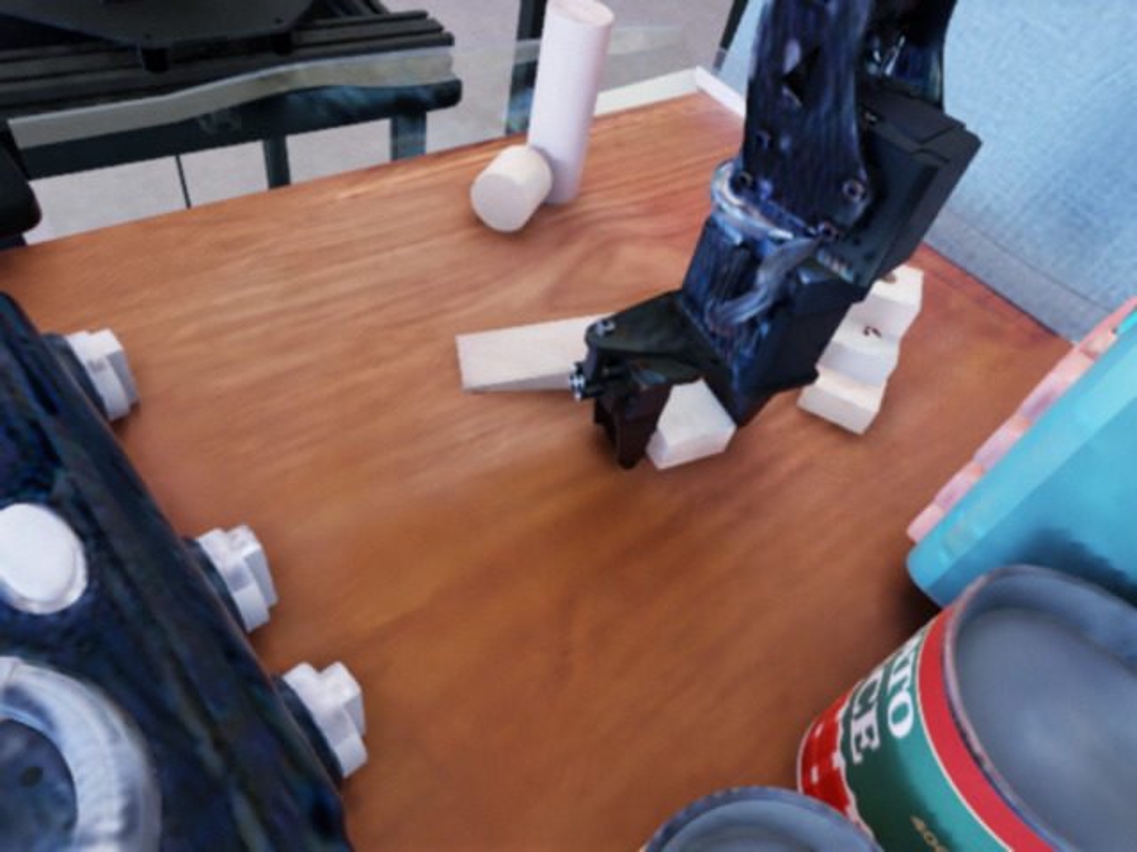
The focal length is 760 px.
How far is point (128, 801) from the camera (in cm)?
14.8
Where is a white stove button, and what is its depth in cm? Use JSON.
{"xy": [31, 551], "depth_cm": 17.9}
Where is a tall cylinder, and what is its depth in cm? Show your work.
Location: (578, 25)
Endpoints: (535, 94), (595, 106)
Apparent size = sqrt((595 - 535)**2 + (106 - 94)**2) = 61 px
Real size ~ 2.8 cm
Distance = focal length * real size / apparent size = 760 * 2.8 / 61 = 34.9 cm
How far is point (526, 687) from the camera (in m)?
0.224
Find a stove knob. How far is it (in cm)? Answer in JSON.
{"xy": [340, 712], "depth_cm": 18.1}
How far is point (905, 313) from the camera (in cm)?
30.8
